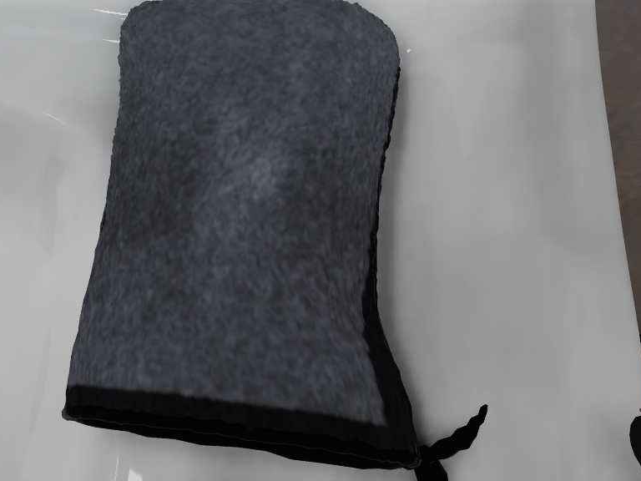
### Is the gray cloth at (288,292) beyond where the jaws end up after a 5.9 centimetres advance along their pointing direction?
no

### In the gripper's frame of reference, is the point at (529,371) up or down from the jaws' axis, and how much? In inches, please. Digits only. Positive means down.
1.1

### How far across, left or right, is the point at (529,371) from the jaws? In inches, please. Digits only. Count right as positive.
2.5

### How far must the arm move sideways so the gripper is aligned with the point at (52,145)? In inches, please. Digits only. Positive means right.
-3.6

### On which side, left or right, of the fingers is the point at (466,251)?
right

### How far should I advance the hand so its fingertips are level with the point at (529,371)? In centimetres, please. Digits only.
3.3

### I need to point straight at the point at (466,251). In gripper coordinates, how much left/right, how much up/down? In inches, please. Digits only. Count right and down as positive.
(2.2, 0.4)

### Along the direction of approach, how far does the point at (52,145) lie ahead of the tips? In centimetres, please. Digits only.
13.6

